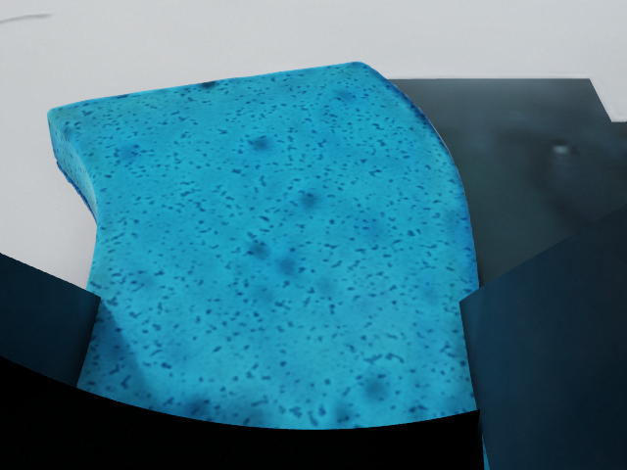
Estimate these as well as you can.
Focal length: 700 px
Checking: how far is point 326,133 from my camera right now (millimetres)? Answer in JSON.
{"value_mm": 133}
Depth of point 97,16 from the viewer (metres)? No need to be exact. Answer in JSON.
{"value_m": 0.24}
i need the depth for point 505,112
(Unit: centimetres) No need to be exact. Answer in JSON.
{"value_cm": 19}
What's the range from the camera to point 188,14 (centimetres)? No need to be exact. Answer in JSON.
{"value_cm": 24}
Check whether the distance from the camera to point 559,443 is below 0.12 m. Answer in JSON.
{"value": true}
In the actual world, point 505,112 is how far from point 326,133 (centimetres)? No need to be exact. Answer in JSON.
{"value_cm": 8}
